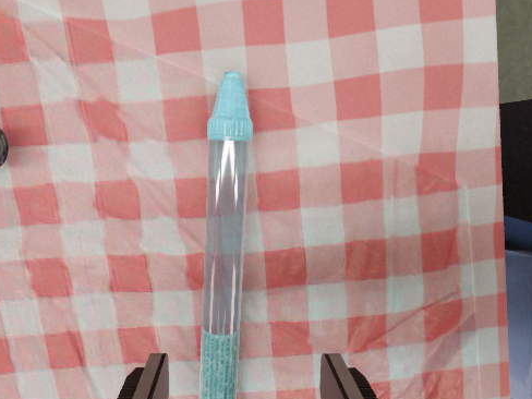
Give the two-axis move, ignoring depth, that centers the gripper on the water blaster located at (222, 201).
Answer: You'd go 1 cm to the left and 6 cm up.
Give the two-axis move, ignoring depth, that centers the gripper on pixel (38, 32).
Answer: You'd go 14 cm to the left and 17 cm up.
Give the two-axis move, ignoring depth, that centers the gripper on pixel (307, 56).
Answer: You'd go 5 cm to the right and 16 cm up.
